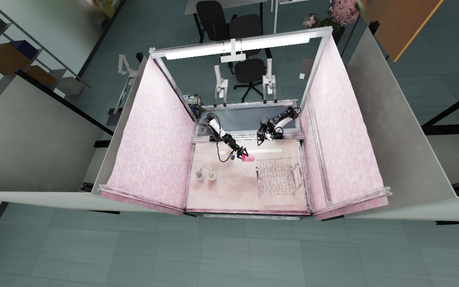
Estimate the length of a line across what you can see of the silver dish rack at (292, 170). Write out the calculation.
Physical size ≈ 32.6 cm
Edges: (256, 178), (302, 174)
Size in pixels = √((302 − 256)² + (178 − 174)²) = 46 px
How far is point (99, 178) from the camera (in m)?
0.948
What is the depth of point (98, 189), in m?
0.851
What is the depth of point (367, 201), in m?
0.776
